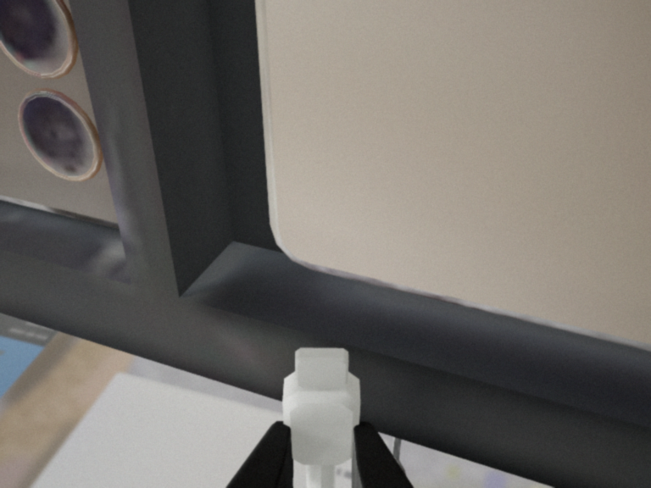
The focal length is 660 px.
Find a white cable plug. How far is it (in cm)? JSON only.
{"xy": [316, 381], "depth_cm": 10.2}
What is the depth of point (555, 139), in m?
0.094
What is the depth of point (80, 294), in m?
0.138
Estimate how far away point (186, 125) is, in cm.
11.6
